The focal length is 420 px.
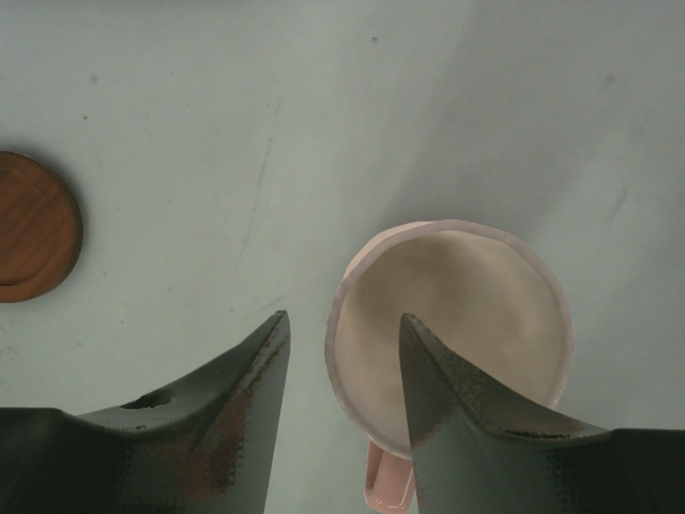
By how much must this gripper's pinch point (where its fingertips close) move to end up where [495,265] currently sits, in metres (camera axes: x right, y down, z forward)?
(0.067, -0.014, 0.043)

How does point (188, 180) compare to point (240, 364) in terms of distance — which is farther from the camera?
point (188, 180)

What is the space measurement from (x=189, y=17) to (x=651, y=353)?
33.8 cm

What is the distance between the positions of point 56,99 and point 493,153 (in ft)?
0.858

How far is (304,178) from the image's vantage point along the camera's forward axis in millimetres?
249

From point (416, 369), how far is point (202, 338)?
181 mm

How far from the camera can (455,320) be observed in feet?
0.784

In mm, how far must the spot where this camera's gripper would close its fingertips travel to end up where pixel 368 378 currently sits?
55

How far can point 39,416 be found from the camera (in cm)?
3.4

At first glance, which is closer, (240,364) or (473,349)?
(240,364)

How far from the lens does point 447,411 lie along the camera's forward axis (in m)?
0.084

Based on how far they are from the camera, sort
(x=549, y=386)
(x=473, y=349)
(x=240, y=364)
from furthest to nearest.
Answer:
(x=473, y=349) → (x=549, y=386) → (x=240, y=364)

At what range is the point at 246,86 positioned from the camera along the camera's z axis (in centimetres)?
24.5

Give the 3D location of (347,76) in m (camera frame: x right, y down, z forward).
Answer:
(0.003, -0.105, 0.243)

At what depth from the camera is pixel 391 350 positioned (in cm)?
23.3

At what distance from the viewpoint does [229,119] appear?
0.247 metres

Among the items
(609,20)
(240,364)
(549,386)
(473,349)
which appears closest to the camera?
(240,364)

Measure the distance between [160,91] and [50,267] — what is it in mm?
123

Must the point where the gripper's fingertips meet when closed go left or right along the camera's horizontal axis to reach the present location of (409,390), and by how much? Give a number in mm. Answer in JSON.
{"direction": "right", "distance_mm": 20}

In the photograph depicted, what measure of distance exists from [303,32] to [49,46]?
15.0 cm

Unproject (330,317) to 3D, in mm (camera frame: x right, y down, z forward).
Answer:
(-4, 20, 139)

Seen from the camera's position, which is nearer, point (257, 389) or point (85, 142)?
point (257, 389)

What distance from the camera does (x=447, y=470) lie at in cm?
8.3

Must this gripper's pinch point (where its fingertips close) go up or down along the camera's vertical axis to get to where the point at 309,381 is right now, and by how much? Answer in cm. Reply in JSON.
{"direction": "down", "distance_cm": 6.0}

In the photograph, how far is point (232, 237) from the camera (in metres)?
0.254

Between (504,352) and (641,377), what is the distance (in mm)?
135

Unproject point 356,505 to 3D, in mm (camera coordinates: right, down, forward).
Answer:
(9, 159, 267)
